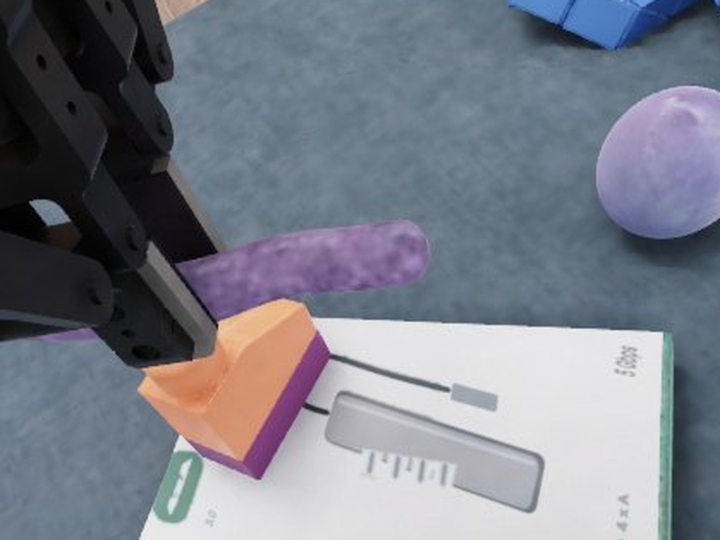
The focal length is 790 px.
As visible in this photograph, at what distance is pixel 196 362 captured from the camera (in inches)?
10.47

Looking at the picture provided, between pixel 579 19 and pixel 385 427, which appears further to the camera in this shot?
pixel 579 19

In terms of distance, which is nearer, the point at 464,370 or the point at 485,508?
the point at 485,508

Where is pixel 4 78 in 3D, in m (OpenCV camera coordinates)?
(-0.055, -0.029, 0.121)

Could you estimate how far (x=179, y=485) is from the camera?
12.63 inches

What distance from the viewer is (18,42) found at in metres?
0.121

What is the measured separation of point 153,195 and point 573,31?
0.339 meters

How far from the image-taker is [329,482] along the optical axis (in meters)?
0.305

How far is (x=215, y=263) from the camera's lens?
0.185 meters

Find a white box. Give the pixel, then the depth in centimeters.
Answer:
(456, 506), 28.6 centimeters

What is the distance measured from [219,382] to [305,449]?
0.192ft

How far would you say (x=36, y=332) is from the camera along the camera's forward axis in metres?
0.138

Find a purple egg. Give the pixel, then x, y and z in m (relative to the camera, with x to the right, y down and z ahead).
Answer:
(648,171), at (0.116, -0.039, 0.325)

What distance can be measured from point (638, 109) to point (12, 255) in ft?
0.940

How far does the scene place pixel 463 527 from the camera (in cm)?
28.0

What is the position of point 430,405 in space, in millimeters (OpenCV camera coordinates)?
(28, 54, 315)

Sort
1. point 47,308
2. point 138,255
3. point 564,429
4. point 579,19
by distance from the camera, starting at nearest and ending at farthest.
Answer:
point 47,308 < point 138,255 < point 564,429 < point 579,19

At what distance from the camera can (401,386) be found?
0.324m

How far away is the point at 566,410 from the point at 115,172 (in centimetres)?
19.4

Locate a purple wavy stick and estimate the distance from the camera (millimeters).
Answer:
(220, 286), 184 millimeters
